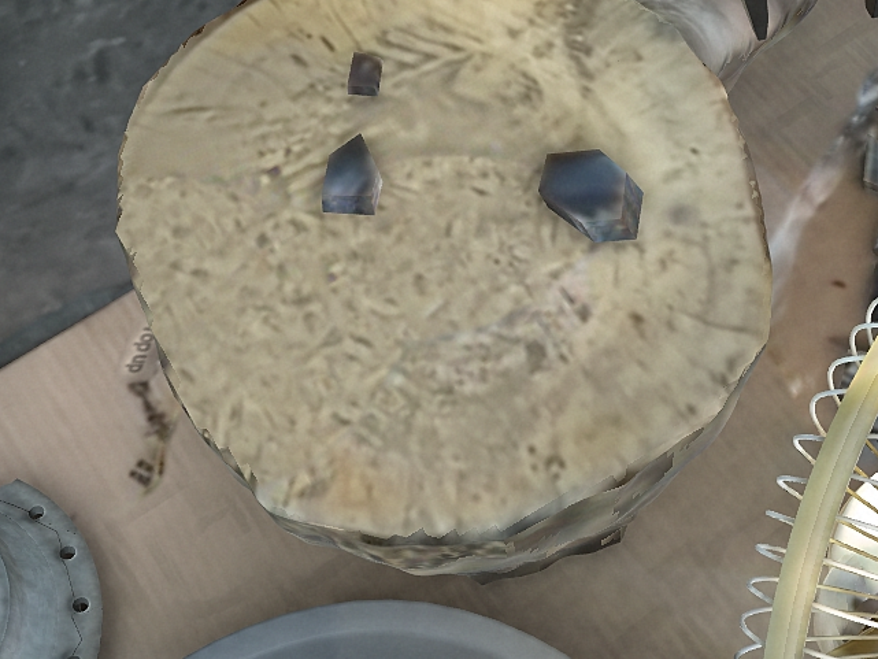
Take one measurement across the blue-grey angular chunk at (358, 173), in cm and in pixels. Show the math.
Real span ≈ 2.7 cm
Edges: (326, 171), (380, 175)
Span in pixels = √((380 − 326)² + (175 − 171)²) = 54 px
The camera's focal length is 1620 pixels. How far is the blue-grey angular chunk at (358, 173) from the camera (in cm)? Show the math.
Depth = focal length × real span ÷ span in pixels = 1620 × 2.7 ÷ 54 = 81.0 cm
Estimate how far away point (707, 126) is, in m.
0.80
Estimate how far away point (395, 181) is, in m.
0.79
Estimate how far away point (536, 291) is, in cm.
76.2
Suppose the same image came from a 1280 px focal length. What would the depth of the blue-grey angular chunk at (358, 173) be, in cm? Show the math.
Depth = focal length × real span ÷ span in pixels = 1280 × 2.7 ÷ 54 = 64.0 cm
